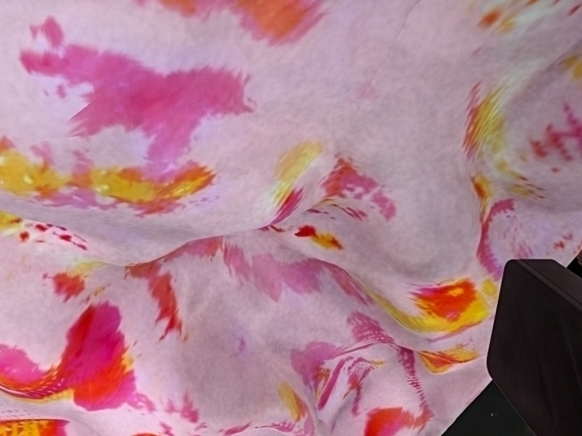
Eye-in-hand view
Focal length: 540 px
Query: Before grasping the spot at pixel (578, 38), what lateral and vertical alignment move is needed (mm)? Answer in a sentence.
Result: Before approaching the spot at pixel (578, 38), the arm must first move 70 millimetres to the right and 43 millimetres up.
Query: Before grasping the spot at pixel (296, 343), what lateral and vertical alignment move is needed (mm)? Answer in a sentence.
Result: Before approaching the spot at pixel (296, 343), the arm must first move 28 millimetres to the right and 75 millimetres down.
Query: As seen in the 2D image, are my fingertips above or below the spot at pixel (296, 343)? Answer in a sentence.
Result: In the 2D image, the fingertips are above the spot at pixel (296, 343).
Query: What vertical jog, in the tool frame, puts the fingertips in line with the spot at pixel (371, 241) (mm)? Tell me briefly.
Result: It's 18 millimetres down in the gripper's frame.
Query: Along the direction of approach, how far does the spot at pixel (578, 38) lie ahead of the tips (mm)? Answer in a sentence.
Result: In the gripper's forward direction, the gap from the tips to the spot at pixel (578, 38) measures 23 millimetres.
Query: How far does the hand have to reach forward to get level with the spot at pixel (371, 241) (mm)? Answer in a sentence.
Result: The forward offset of the spot at pixel (371, 241) from the gripper's fingertips along the gripper's pointing direction is 63 millimetres.
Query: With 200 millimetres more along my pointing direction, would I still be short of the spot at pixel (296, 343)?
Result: No
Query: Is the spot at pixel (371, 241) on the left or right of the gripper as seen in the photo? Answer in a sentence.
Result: To bring the tool in line with the spot at pixel (371, 241), nudge it right.
